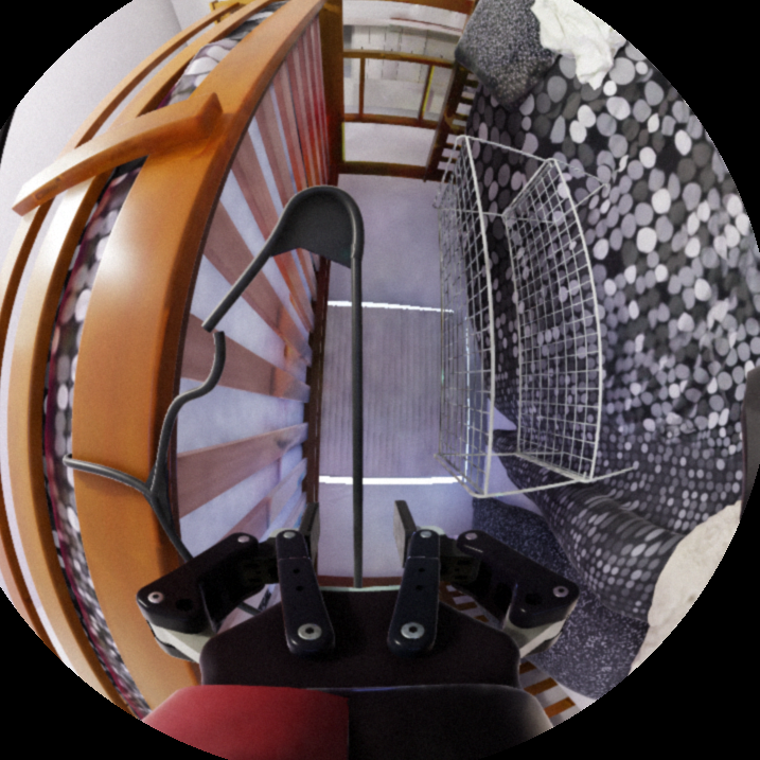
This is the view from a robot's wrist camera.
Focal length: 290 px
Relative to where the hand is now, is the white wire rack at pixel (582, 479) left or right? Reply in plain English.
Pretty sure it's right.
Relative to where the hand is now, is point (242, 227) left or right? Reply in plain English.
Pretty sure it's left.
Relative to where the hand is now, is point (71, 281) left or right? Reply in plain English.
Pretty sure it's left.
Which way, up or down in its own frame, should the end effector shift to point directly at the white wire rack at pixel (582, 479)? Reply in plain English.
Shift down.
